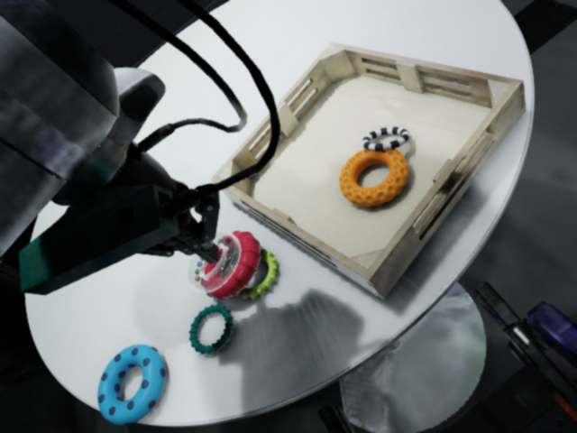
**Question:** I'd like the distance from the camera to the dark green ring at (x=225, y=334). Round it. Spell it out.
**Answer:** Fifty-five centimetres

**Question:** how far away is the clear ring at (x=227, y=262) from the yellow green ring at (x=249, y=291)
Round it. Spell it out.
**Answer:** Five centimetres

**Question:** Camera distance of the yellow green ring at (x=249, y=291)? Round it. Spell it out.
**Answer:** Fifty-seven centimetres

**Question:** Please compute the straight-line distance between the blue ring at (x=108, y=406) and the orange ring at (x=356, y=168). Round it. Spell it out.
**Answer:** Forty-two centimetres

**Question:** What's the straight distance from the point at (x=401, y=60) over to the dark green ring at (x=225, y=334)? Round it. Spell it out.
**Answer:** Forty-two centimetres

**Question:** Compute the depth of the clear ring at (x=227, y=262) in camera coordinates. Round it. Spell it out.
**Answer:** Fifty-four centimetres

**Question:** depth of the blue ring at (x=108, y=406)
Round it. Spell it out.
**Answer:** Fifty-five centimetres

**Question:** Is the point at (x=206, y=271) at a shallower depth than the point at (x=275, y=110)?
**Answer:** Nope

